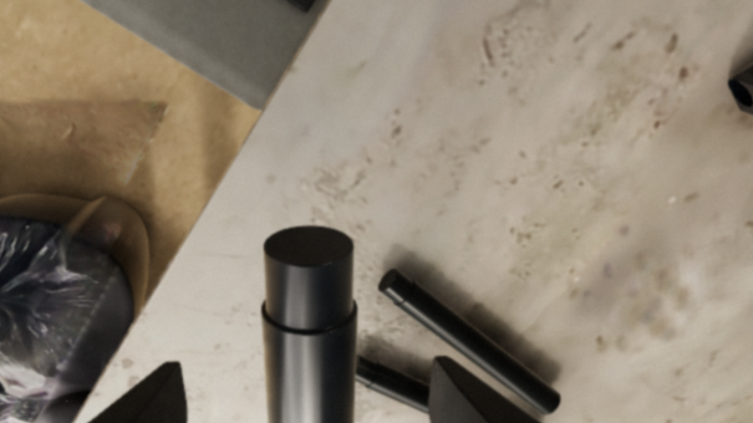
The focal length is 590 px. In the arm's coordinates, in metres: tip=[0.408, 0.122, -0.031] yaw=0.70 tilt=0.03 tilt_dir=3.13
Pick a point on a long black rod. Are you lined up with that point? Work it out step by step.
Long black rod: at (454, 335)
Going straight down, the gripper lands at: (307, 365)
Error right in the image ≈ 0.081 m
Error up in the image ≈ -0.119 m (measured in the arm's xy plane; from this camera angle, the point appears above the landing spot)
Image right, in the arm's axes = (cos(yaw), sin(yaw)) = (cos(0.70), sin(0.70)) = (0.765, 0.644)
Image up, in the arm's axes = (-sin(yaw), cos(yaw)) = (-0.644, 0.765)
Move = error right · image right + error up · image up = 0.081 · (0.765, 0.644) + (-0.119) · (-0.644, 0.765) = (0.139, -0.039) m
Target = tip + move = (0.408, 0.122) + (0.139, -0.039) = (0.547, 0.083) m
Distance to move = √(0.139² + (-0.039)²) = 0.144 m
Lined up (within 0.02 m)? 0.144 ≥ 0.02, so no
